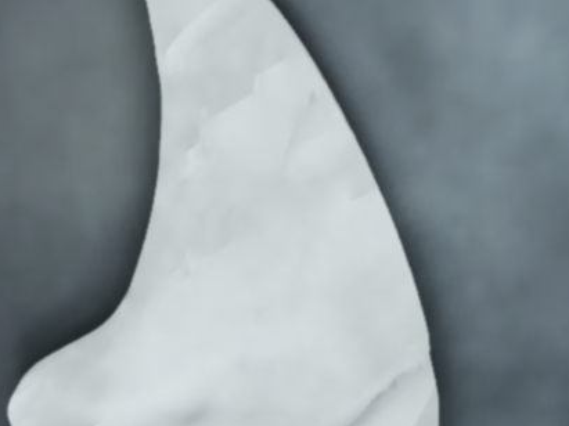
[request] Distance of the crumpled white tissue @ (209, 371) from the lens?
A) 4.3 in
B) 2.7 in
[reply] A
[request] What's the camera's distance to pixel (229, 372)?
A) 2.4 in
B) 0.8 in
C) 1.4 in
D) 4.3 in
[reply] D
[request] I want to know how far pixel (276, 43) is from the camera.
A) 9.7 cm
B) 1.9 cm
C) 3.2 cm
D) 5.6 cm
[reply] A
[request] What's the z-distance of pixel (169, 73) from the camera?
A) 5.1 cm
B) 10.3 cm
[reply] B
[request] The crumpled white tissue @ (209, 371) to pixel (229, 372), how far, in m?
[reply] 0.002 m
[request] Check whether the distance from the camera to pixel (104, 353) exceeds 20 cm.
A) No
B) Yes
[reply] A
